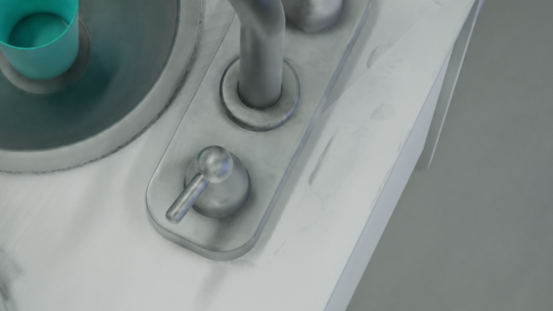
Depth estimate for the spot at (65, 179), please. About 0.957 metres
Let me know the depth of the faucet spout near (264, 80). About 0.903 metres
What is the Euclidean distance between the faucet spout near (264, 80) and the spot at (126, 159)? About 0.093 metres
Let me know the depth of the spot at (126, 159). About 0.959 metres
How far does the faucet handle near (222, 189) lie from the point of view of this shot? About 0.909 metres
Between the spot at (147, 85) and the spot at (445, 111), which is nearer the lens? The spot at (147, 85)
